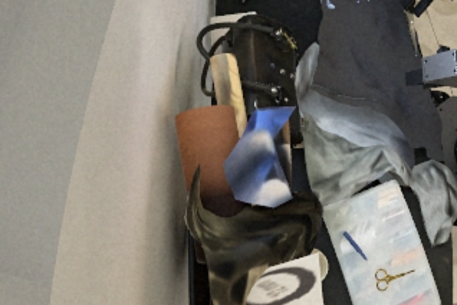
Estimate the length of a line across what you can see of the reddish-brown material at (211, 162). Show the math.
True size: about 18.4 cm
Edge pixels: (202, 106), (221, 216)
Size in pixels = sqrt((221 - 202)^2 + (216 - 106)^2) = 112 px
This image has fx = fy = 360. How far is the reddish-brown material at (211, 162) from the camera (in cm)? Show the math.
Depth = focal length * true size / size in pixels = 360 * 18.4 / 112 = 59.1 cm
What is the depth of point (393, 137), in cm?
76.3
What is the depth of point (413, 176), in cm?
70.7
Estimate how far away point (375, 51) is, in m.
0.82
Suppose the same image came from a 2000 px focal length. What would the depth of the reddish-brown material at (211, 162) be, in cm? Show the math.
Depth = focal length * true size / size in pixels = 2000 * 18.4 / 112 = 328.6 cm
